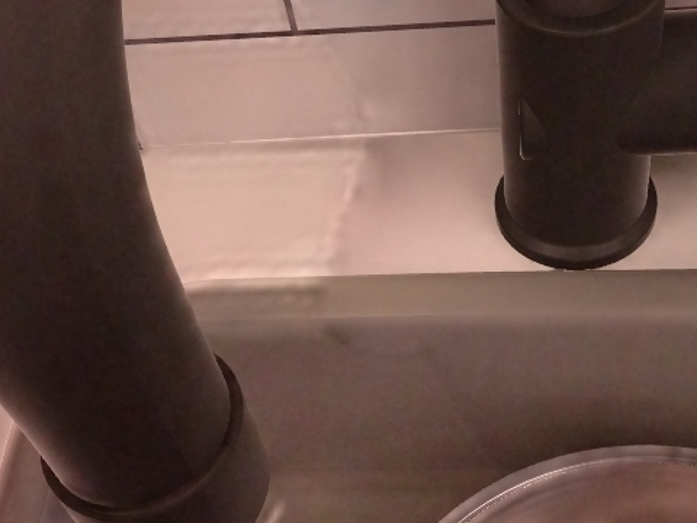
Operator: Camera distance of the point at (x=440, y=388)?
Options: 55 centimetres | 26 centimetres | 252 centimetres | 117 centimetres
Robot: 26 centimetres
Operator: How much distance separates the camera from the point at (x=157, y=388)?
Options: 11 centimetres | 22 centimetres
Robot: 11 centimetres
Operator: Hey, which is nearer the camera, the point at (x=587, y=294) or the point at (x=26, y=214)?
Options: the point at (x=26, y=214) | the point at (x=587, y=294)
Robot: the point at (x=26, y=214)
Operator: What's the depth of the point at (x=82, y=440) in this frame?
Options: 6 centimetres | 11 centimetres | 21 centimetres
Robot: 11 centimetres
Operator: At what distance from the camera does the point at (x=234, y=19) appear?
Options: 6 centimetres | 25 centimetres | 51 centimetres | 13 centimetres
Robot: 25 centimetres
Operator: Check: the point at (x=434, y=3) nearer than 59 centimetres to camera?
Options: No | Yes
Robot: Yes
